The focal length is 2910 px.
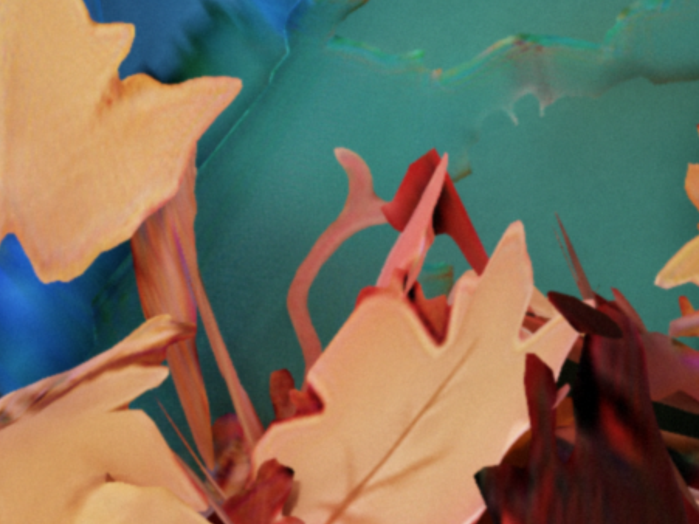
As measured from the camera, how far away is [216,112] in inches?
24.13

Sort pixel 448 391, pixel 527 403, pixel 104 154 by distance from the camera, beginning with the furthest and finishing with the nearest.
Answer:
1. pixel 104 154
2. pixel 448 391
3. pixel 527 403

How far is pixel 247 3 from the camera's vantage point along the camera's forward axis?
75.9 centimetres

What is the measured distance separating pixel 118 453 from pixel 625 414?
0.353 feet

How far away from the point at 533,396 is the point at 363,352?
8.3cm

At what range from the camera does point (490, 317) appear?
0.584m

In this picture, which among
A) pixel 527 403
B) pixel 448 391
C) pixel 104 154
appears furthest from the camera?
pixel 104 154

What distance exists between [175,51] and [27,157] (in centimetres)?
12.1

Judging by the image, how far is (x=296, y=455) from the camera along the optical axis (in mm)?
605

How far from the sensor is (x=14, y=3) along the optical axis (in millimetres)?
636

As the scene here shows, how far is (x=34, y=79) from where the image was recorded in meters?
0.628

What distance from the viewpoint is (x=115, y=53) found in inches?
24.55

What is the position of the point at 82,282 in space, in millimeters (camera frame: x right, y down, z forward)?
(-66, 5, 726)

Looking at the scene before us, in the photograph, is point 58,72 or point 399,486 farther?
point 58,72

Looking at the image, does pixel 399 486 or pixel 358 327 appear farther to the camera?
pixel 358 327

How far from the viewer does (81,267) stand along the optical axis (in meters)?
0.611

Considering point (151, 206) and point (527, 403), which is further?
point (151, 206)

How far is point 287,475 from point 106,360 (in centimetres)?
4.7

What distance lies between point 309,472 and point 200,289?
0.071m

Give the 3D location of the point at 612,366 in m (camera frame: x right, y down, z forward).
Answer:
(0.048, 0.019, 0.534)

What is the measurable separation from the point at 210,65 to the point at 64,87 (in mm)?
124

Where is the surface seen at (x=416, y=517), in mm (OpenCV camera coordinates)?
(13, 49, 556)

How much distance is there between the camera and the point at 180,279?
0.635 metres
